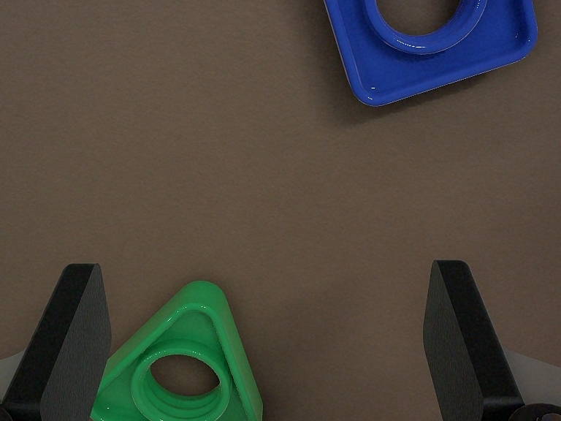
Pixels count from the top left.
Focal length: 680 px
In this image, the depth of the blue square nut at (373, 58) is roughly 15.8 centimetres.
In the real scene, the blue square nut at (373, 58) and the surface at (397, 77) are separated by 0.7 centimetres, point to point.
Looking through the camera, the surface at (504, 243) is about 18.5 centimetres away.
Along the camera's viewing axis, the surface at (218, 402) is 19.0 centimetres out.
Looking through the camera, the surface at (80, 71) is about 17.1 centimetres away.
